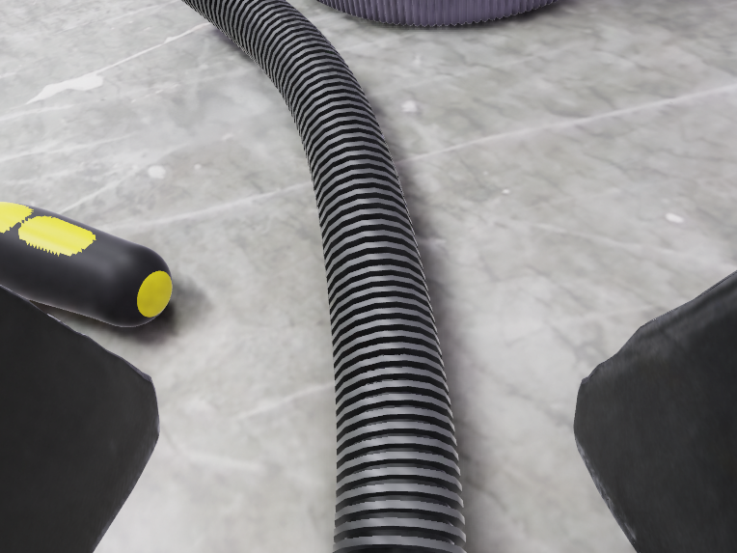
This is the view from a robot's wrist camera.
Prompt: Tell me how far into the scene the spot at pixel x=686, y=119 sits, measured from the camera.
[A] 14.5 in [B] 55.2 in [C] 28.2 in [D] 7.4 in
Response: D

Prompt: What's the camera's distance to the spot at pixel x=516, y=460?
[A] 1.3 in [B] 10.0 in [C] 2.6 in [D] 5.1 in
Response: D

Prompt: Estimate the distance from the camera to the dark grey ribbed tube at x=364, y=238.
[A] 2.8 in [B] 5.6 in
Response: B

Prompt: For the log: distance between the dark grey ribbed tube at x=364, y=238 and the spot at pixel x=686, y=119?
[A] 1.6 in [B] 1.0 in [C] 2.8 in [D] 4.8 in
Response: D

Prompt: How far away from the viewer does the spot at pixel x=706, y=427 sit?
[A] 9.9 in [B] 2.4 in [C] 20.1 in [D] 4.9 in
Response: B

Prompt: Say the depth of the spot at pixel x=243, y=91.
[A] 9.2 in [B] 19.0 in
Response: A

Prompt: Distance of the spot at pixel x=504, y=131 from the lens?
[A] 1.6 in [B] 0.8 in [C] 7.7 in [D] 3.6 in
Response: C

